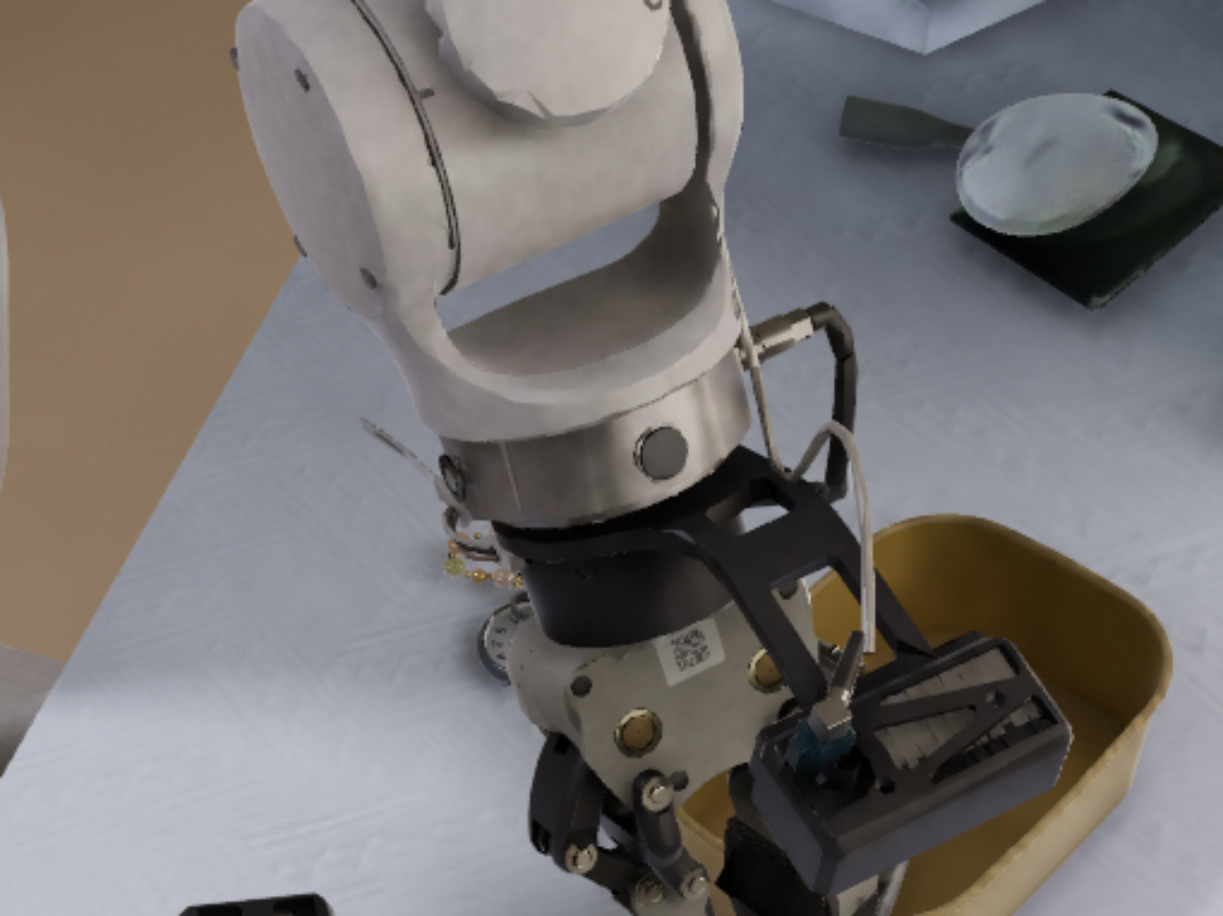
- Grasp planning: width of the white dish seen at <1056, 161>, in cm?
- about 8.1 cm
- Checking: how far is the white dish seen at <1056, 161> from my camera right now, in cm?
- about 113.9 cm
